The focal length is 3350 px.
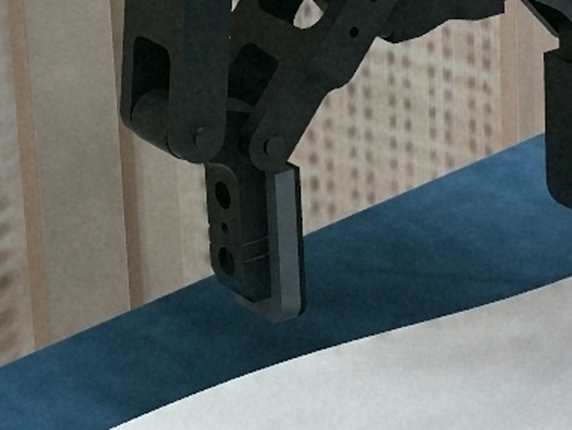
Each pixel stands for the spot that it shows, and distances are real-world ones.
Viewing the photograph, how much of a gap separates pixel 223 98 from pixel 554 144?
0.378 feet

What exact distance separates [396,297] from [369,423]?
12.0 cm

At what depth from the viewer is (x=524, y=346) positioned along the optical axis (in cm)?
72.7

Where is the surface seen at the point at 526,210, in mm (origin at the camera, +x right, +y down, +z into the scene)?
(62, -1, 857)

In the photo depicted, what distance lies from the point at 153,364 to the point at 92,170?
0.409 ft

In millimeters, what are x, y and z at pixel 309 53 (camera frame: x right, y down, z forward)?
(5, -35, 727)

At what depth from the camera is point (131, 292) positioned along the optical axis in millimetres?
925

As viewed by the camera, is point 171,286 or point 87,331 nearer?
point 87,331

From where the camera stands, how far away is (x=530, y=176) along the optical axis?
2.883 ft

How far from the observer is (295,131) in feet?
2.410

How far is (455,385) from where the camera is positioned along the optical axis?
70.8cm

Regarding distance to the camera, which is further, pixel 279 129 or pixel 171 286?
pixel 171 286

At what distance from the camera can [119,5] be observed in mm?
893

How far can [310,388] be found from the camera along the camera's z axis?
2.327 feet

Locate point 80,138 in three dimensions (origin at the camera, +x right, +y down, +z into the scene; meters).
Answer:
(-0.055, -0.020, 0.888)

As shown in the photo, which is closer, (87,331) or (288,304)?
(288,304)

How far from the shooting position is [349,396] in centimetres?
70.5

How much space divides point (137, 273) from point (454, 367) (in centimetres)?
22.0

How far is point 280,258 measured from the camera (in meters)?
0.744

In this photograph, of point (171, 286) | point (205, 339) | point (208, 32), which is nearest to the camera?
point (208, 32)

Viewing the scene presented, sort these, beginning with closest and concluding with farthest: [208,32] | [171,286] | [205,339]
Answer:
[208,32] < [205,339] < [171,286]

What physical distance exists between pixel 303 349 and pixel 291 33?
88 millimetres
